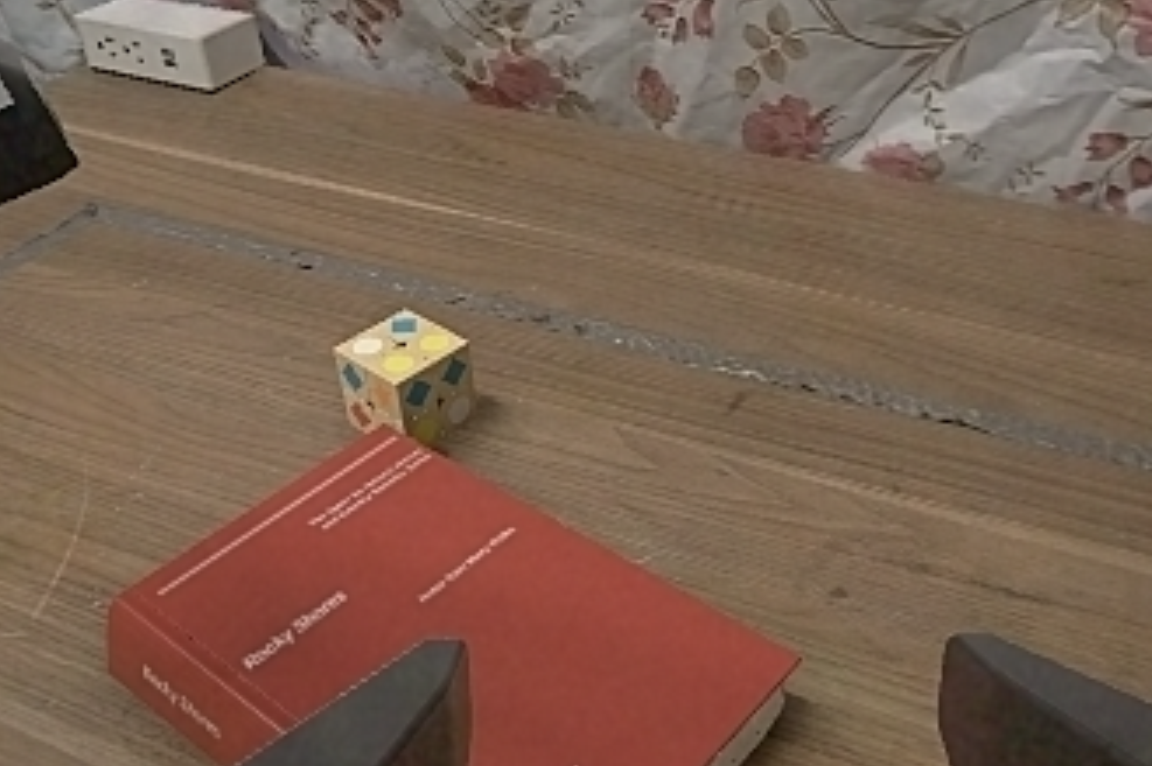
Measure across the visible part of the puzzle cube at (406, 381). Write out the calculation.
True size ≈ 6.9 cm
Opposite edges: (343, 395), (472, 367)
Size in the image = sqrt((472 - 343)^2 + (395 - 367)^2) = 132 px
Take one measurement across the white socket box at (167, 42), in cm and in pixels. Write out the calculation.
True size ≈ 15.9 cm
Opposite edges: (77, 28), (265, 59)
Size in the image = sqrt((265 - 77)^2 + (59 - 28)^2) = 191 px
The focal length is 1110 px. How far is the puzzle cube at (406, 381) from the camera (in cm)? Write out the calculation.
Distance from the camera = focal length * true size / size in the image = 1110 * 6.9 / 132 = 58.0 cm
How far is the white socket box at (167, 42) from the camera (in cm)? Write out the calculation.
Distance from the camera = focal length * true size / size in the image = 1110 * 15.9 / 191 = 92.4 cm
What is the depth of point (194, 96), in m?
0.94
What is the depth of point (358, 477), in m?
0.51
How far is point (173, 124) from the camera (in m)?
0.89
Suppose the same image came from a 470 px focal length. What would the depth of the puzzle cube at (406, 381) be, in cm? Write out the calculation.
Distance from the camera = focal length * true size / size in the image = 470 * 6.9 / 132 = 24.6 cm
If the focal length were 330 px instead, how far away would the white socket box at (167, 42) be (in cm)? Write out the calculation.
Distance from the camera = focal length * true size / size in the image = 330 * 15.9 / 191 = 27.5 cm
